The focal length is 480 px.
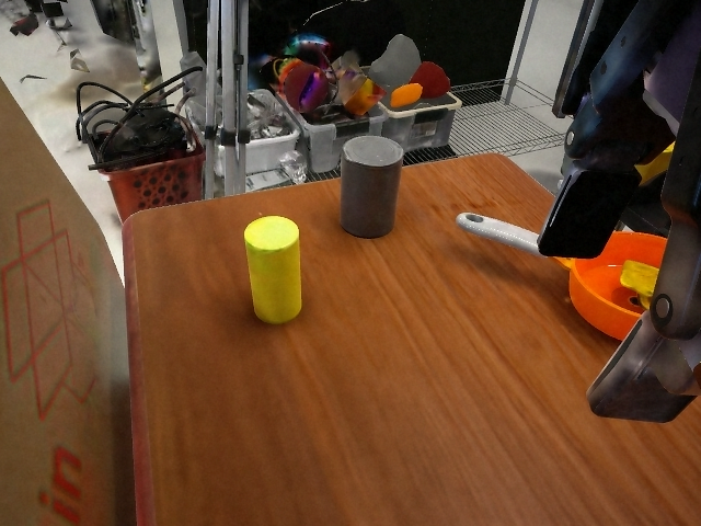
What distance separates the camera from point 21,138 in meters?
0.31

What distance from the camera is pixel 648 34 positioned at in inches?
4.31

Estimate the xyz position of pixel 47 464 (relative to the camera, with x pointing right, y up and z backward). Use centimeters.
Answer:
(-13.3, -8.8, -21.1)

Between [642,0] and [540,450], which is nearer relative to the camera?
[642,0]

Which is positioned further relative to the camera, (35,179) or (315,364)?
(35,179)

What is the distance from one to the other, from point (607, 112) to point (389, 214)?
0.723 ft

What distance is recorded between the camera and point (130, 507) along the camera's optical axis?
30.2 centimetres

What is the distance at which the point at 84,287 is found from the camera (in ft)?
1.06

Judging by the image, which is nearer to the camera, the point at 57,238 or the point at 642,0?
the point at 642,0

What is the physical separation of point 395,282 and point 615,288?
14.7 cm

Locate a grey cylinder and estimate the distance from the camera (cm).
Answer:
(367, 206), 33.8 cm

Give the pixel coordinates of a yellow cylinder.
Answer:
(279, 294)

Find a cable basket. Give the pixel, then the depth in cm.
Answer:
(145, 176), 140.5 cm

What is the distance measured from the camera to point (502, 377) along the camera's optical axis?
0.889ft

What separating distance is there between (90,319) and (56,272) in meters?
0.04

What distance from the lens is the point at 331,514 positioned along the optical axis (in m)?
0.21

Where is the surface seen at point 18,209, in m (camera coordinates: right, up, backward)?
(-0.187, 0.030, -0.270)

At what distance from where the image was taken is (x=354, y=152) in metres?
0.33

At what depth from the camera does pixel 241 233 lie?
35.6cm

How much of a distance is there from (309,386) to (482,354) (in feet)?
0.34
